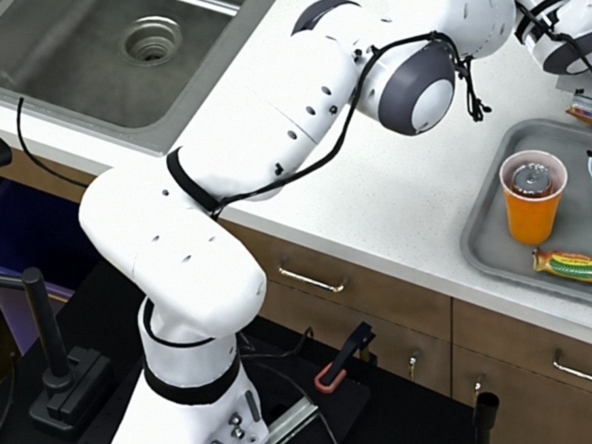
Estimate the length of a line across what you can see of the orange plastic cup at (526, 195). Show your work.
Actual size ~ 13.2 cm
Endpoints: (513, 237), (541, 151)
Size in pixels = sqrt((541 - 513)**2 + (237 - 151)**2) = 90 px
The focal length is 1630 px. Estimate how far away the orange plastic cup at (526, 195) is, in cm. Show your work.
Depth = focal length * actual size / size in pixels = 1630 * 13.2 / 90 = 239.1 cm
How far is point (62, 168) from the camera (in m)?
2.561
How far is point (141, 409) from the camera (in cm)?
197.5
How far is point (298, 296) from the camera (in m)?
2.525
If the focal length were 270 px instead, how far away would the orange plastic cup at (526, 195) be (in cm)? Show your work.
Depth = focal length * actual size / size in pixels = 270 * 13.2 / 90 = 39.6 cm
